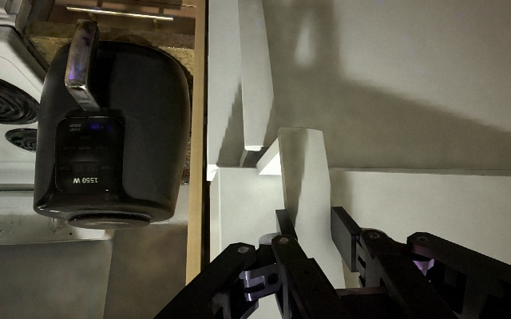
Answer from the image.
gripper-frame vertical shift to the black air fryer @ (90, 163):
Down: 0.020m
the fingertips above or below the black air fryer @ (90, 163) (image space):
Below
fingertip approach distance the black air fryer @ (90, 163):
0.247m
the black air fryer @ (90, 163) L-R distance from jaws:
Left: 0.287m
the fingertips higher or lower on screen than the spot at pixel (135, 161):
Lower
